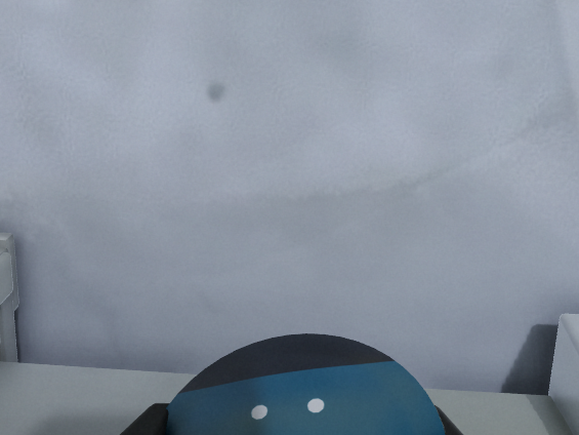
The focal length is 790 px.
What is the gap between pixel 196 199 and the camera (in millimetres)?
283

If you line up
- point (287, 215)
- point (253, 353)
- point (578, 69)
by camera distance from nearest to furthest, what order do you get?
1. point (253, 353)
2. point (578, 69)
3. point (287, 215)

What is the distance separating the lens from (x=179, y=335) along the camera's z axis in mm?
303

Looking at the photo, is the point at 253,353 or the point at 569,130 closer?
the point at 253,353

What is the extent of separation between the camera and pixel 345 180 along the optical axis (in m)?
0.28

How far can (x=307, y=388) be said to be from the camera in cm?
10.5

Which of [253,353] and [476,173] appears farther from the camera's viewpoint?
[476,173]

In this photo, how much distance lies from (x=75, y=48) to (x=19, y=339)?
0.12 metres

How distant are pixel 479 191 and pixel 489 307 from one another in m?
0.04

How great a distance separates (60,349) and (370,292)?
0.12 metres

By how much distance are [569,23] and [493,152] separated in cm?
4.9

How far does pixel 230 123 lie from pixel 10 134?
0.08m

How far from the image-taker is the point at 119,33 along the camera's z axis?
264 millimetres

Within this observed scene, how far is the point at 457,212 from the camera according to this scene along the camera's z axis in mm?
277

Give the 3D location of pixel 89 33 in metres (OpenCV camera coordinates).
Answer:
(-0.067, -0.062, 0.265)

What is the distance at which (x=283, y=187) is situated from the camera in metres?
0.28

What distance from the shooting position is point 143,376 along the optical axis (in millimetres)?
281

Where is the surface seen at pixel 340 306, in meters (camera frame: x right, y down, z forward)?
(0.019, 0.032, 0.293)

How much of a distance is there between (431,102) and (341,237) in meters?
0.06

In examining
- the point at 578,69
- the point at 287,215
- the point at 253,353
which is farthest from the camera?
the point at 287,215

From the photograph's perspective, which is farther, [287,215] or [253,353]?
[287,215]

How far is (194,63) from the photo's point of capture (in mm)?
266

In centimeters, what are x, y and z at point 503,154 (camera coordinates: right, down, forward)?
(7.4, -2.2, 26.9)
